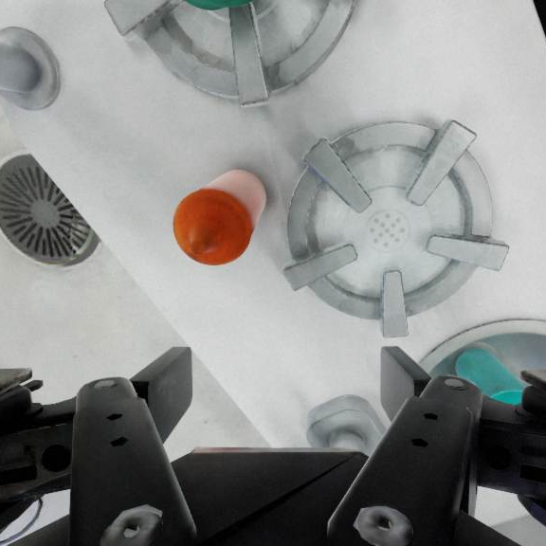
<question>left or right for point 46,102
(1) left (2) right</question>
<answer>1</answer>
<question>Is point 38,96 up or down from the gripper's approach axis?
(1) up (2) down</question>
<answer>1</answer>
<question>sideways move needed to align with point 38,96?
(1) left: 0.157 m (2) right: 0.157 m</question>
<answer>1</answer>
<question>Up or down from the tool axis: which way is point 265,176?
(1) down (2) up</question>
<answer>2</answer>
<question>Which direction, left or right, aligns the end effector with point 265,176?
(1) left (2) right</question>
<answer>1</answer>
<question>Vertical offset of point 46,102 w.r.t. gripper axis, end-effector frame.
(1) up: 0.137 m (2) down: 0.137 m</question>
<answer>1</answer>
